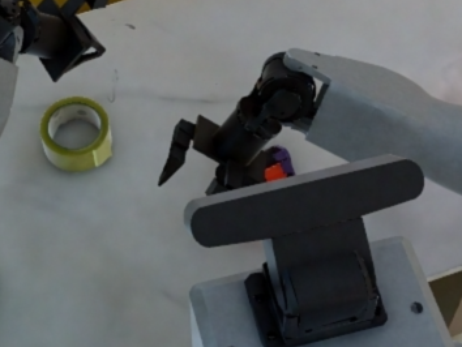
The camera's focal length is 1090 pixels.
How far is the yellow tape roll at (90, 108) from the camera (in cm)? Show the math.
True size ≈ 11.2 cm
Edge pixels: (67, 97), (85, 170)
Apparent size = √((85 - 67)² + (170 - 97)²) = 75 px
Depth = focal length × true size / apparent size = 1090 × 11.2 / 75 = 162.8 cm
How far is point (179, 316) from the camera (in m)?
1.46
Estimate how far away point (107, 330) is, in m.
1.46
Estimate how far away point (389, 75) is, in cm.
128.1
